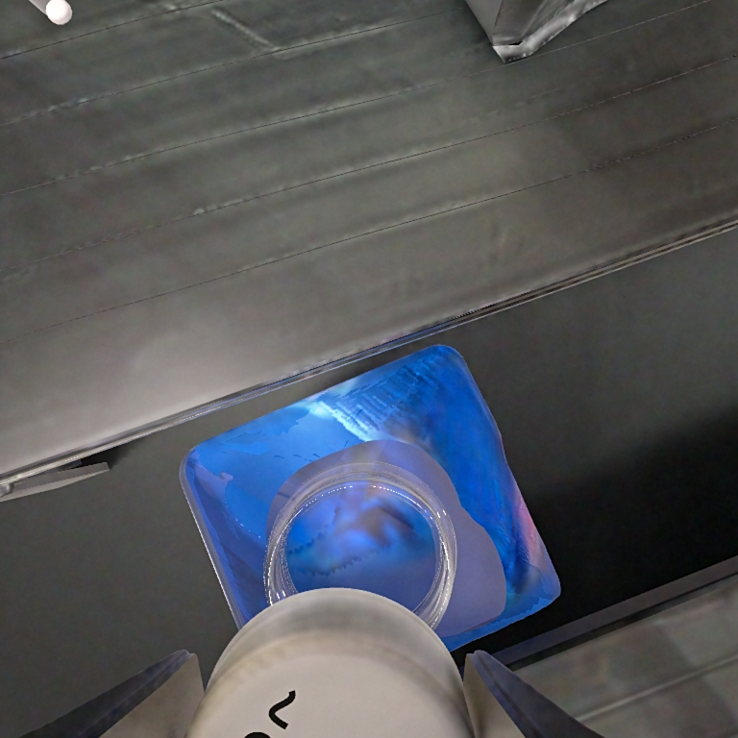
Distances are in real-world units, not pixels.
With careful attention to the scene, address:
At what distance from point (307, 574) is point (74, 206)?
0.101 meters

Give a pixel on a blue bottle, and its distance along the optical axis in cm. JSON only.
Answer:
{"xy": [375, 488], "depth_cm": 14.2}

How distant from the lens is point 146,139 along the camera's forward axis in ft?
0.578

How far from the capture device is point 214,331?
17.5 centimetres

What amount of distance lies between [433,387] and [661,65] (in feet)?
0.295

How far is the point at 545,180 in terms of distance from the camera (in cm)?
18.0

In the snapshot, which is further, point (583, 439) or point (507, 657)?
point (583, 439)

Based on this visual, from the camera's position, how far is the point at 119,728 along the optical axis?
0.262 ft

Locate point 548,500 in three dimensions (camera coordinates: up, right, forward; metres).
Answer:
(-0.054, 0.073, 0.327)

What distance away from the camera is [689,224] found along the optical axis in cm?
18.0

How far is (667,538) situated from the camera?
328 mm

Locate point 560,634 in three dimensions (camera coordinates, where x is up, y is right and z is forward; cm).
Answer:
(-5.9, 4.2, 17.7)

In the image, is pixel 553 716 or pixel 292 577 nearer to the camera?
pixel 553 716

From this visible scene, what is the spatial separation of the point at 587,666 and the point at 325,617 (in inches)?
3.43

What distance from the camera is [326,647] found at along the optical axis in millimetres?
98

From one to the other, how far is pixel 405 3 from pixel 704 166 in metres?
0.077

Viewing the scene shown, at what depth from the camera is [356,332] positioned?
6.96 inches

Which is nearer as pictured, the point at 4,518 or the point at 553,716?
the point at 553,716
